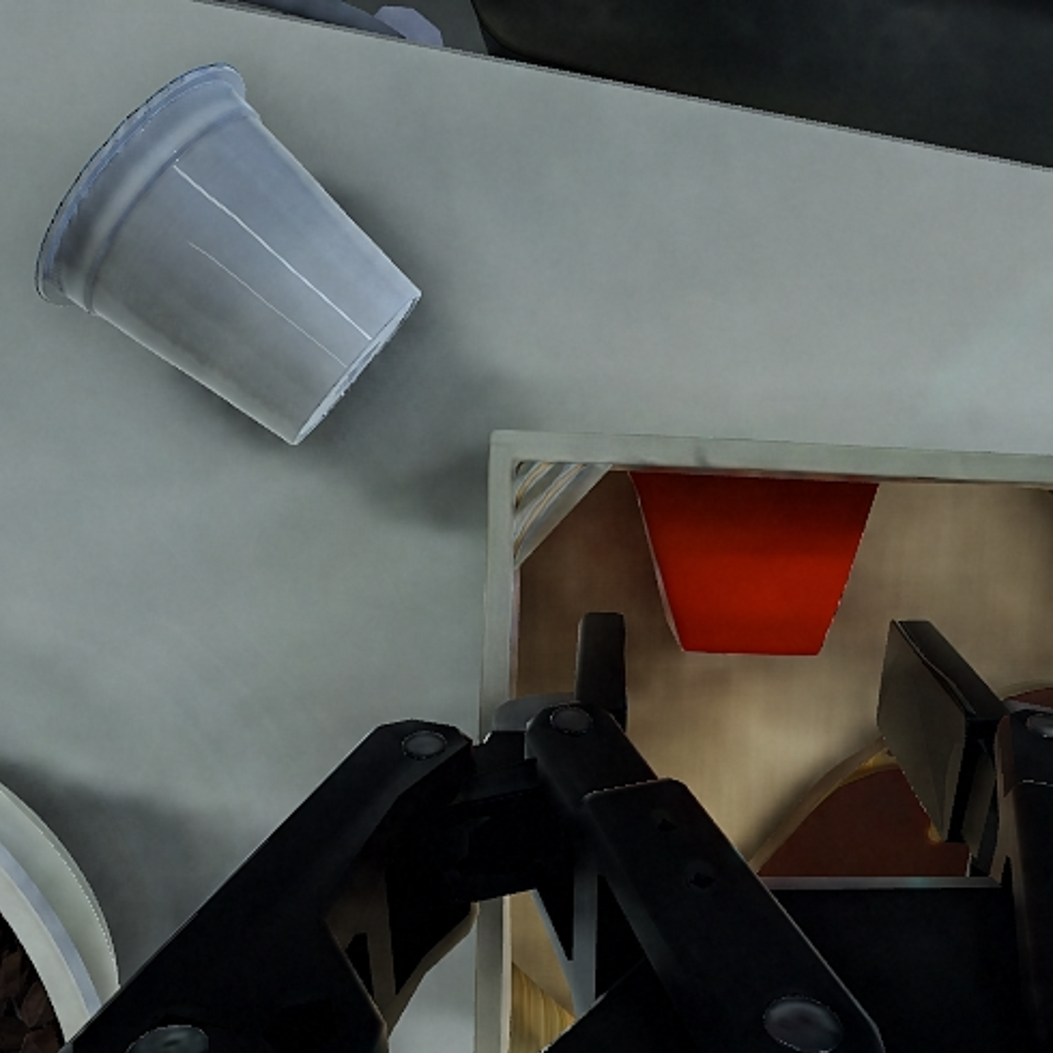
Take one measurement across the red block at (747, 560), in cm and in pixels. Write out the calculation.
Real size: about 3.0 cm
Edge pixels: (743, 655), (752, 477)
Size in the image = sqrt((752 - 743)^2 + (655 - 477)^2) = 178 px
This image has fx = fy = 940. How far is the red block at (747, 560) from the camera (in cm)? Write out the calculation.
Distance from the camera = focal length * real size / size in the image = 940 * 3.0 / 178 = 15.8 cm
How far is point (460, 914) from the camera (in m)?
0.12
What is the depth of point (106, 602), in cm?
19.6
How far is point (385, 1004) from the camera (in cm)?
10.4
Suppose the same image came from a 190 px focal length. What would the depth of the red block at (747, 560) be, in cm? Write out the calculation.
Distance from the camera = focal length * real size / size in the image = 190 * 3.0 / 178 = 3.2 cm
